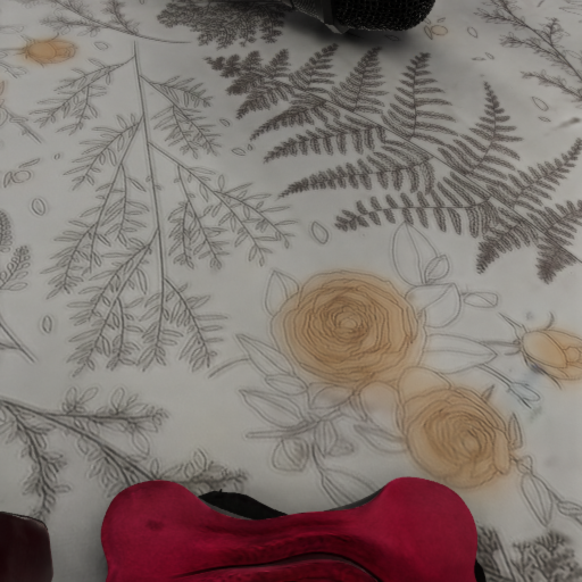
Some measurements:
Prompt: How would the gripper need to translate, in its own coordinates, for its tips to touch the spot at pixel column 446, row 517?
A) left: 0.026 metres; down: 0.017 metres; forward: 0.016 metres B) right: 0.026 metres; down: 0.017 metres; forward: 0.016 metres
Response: B)

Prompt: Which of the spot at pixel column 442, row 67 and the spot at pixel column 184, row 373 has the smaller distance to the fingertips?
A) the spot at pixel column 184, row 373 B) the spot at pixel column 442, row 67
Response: A)

